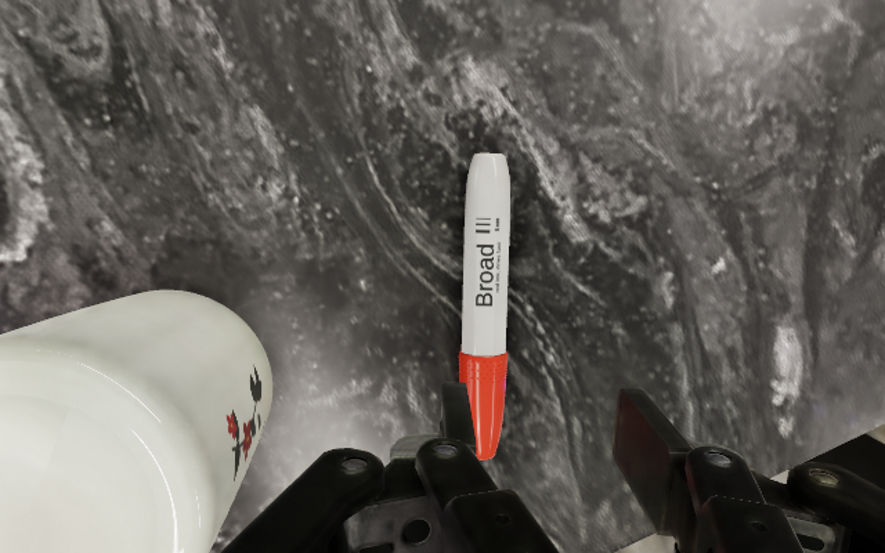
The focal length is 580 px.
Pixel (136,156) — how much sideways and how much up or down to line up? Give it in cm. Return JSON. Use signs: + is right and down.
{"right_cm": -16, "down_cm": -7}
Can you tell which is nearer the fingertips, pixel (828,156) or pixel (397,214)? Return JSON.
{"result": "pixel (397,214)"}
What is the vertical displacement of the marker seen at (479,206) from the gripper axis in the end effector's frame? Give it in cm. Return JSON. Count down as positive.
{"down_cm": -5}
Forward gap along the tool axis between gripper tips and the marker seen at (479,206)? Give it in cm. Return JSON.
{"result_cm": 9}
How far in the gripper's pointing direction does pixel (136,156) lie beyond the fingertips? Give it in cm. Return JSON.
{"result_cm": 10}
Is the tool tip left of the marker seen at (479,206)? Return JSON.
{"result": false}
